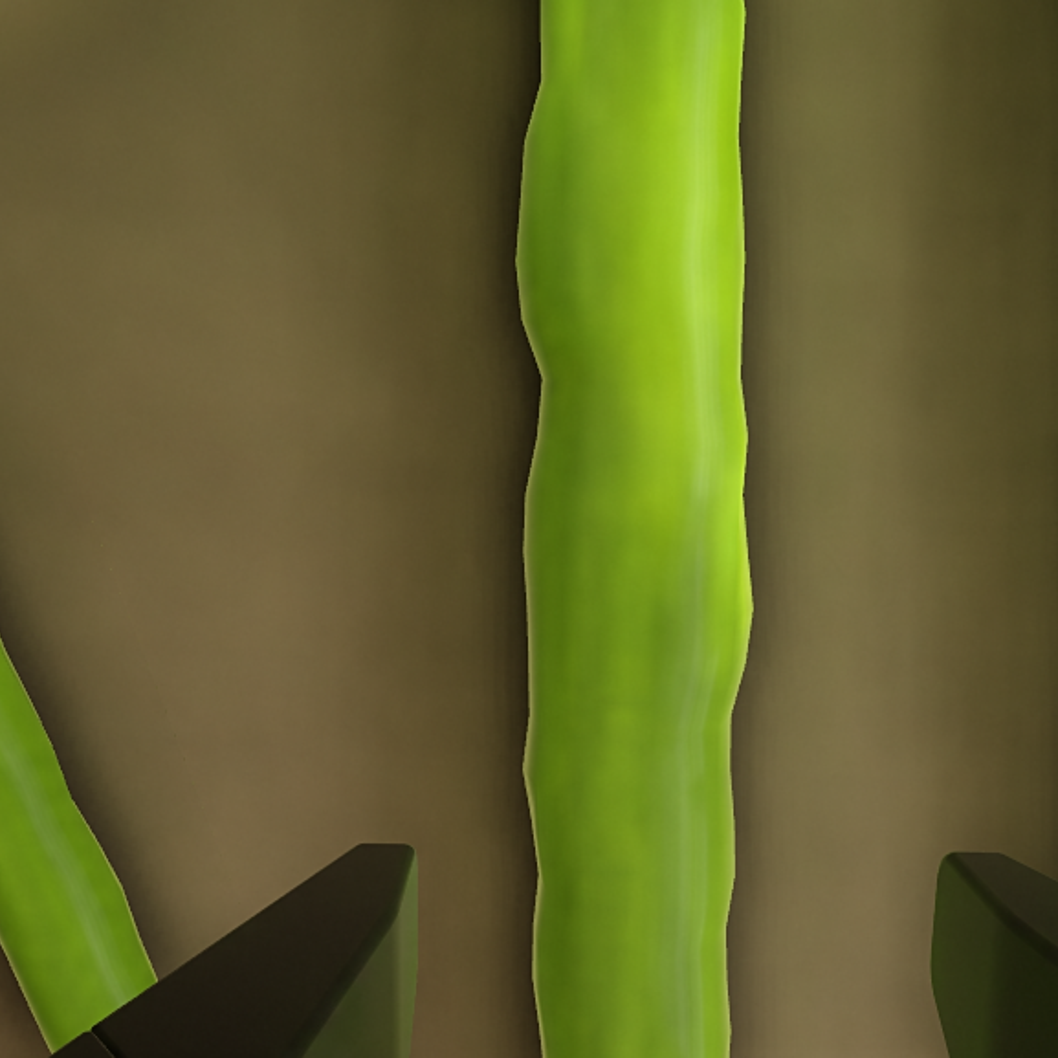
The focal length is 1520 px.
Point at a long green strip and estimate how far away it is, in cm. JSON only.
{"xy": [633, 121], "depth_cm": 13.3}
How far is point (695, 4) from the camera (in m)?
0.133
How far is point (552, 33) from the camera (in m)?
0.139
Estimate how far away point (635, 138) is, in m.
0.133
